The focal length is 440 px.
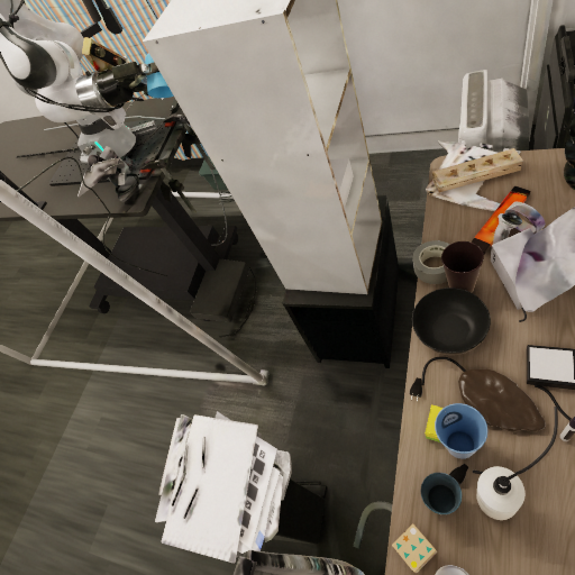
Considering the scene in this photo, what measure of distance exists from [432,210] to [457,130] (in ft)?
4.50

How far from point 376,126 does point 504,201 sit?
148.2 cm

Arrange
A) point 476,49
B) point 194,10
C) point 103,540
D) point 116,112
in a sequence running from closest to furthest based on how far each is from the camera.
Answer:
point 194,10
point 116,112
point 103,540
point 476,49

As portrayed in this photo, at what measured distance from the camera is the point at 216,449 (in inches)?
45.88

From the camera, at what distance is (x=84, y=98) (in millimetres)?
1053

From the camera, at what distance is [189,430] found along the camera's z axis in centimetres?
122.6

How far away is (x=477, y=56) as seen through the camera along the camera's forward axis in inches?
80.31

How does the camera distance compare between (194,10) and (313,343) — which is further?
(313,343)

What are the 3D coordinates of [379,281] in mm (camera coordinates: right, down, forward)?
(321, -22, 1547)

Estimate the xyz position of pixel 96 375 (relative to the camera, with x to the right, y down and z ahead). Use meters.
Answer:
(-0.985, 0.454, 2.272)

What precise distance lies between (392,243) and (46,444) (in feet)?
6.18

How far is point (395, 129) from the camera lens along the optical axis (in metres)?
2.50

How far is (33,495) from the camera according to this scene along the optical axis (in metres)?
2.01

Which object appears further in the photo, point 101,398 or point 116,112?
point 101,398

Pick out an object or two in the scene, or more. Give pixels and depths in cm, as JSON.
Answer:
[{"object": "pump bottle", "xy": [492, 492], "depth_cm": 75.4}, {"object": "brown glossy pouch", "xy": [496, 389], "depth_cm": 94.7}, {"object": "white shelf cabinet", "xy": [277, 120], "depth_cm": 93.2}, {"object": "black bowl", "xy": [465, 319], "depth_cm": 106.7}]

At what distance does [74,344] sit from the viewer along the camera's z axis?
2.44 meters

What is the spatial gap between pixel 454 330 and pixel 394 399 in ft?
2.48

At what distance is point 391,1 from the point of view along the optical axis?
1929 millimetres
